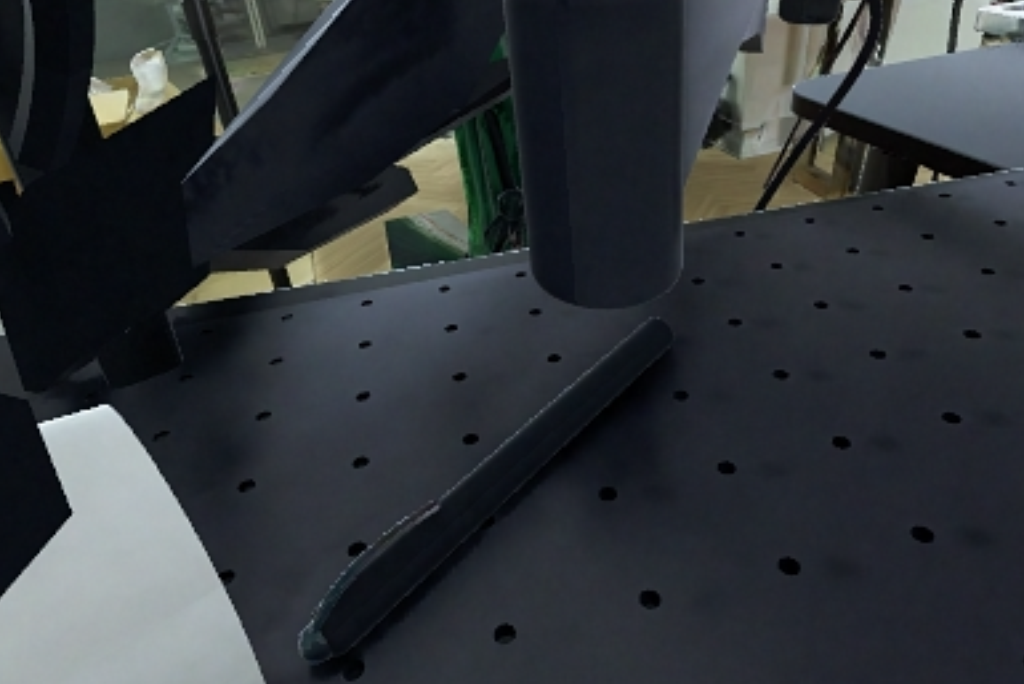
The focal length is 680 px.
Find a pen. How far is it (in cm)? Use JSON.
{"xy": [512, 461], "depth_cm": 16.3}
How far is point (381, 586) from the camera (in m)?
0.137
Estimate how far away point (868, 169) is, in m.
0.530
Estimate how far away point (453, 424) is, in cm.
19.4
